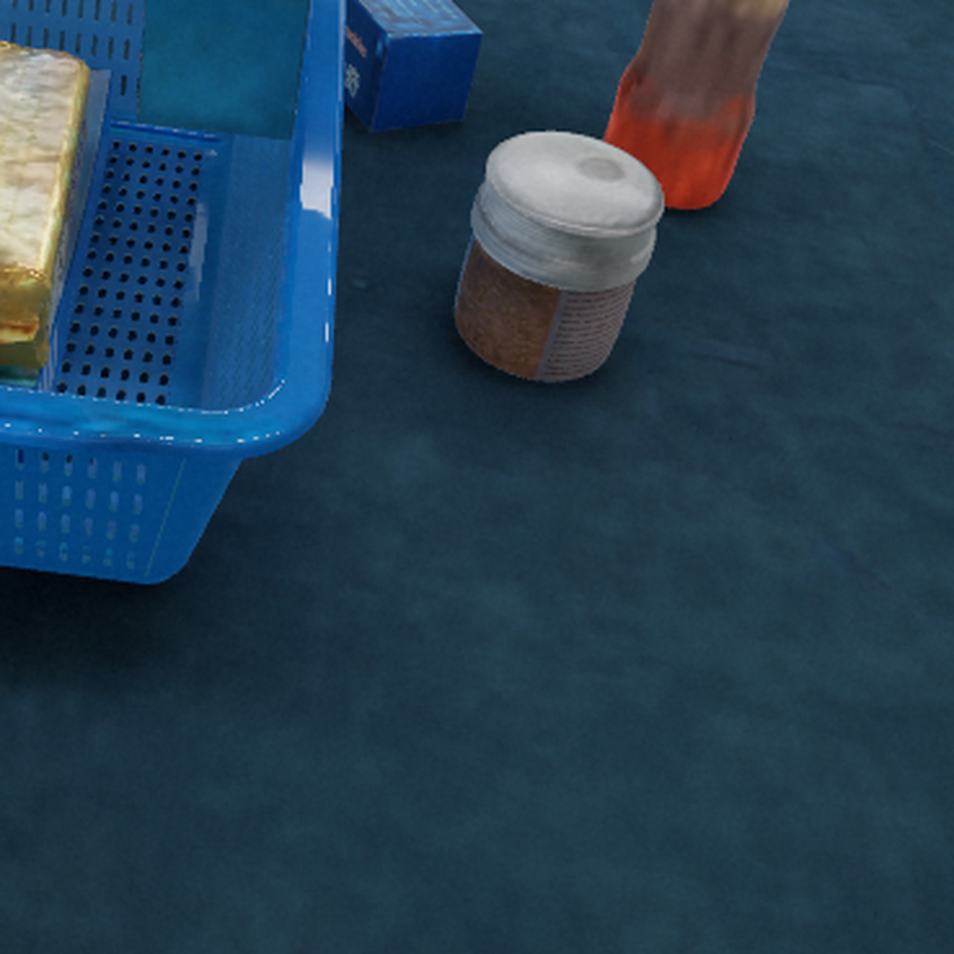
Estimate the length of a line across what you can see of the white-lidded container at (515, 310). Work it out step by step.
True size: about 6.5 cm
Edges: (457, 293), (614, 339)
Size in pixels = sqrt((614 - 457)^2 + (339 - 293)^2) = 164 px
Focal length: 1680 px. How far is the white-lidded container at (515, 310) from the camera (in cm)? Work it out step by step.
Depth = focal length * true size / size in pixels = 1680 * 6.5 / 164 = 66.6 cm
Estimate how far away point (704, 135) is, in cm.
76.0
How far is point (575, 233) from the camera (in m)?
0.630
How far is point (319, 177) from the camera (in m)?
0.585
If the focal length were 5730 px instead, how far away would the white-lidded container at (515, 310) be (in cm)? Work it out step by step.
Depth = focal length * true size / size in pixels = 5730 * 6.5 / 164 = 227.1 cm
